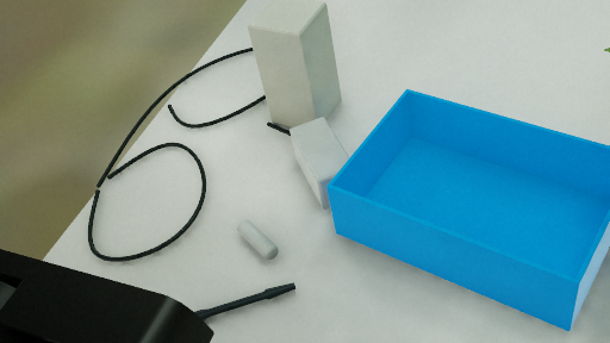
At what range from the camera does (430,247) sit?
1.928 ft

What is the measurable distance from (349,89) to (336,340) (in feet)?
1.098

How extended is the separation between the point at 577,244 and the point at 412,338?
0.171m

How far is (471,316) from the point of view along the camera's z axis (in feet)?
1.903

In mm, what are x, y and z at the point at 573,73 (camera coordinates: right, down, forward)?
(301, -110, 774)

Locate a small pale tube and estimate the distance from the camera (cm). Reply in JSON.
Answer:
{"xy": [269, 250], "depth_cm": 64.5}

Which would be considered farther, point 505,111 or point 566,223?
point 505,111

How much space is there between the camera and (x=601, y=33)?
32.07 inches

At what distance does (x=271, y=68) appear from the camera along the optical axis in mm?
730

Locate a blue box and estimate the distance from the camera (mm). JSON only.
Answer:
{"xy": [500, 186], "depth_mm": 669}

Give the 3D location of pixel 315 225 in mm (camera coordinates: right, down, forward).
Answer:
(10, 53, 678)

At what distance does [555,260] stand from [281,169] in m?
0.292

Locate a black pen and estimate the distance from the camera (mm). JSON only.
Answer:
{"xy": [259, 297], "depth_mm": 619}

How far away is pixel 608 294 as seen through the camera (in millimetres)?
573

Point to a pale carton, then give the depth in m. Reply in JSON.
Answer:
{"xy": [298, 45], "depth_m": 0.687}

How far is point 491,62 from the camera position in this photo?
2.658 ft

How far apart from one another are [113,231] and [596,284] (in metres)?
0.466

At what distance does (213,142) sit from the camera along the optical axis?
31.10 inches

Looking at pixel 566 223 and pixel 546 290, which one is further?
pixel 566 223

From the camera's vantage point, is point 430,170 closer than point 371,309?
No

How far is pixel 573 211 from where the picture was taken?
24.95 inches
